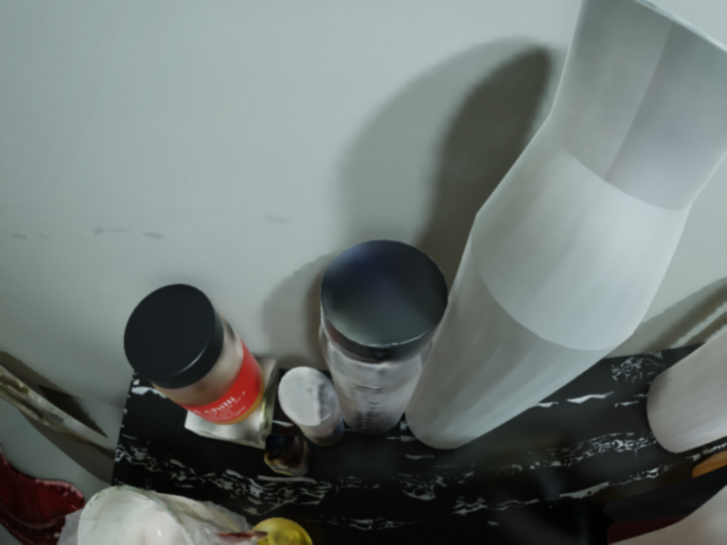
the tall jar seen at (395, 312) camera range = 142 mm
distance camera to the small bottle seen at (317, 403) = 197 mm
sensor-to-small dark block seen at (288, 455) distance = 238 mm
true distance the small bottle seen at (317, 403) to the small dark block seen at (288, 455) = 80 mm
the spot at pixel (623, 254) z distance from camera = 72 mm
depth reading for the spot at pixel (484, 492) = 254 mm
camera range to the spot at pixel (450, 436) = 229 mm
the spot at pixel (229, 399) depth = 223 mm
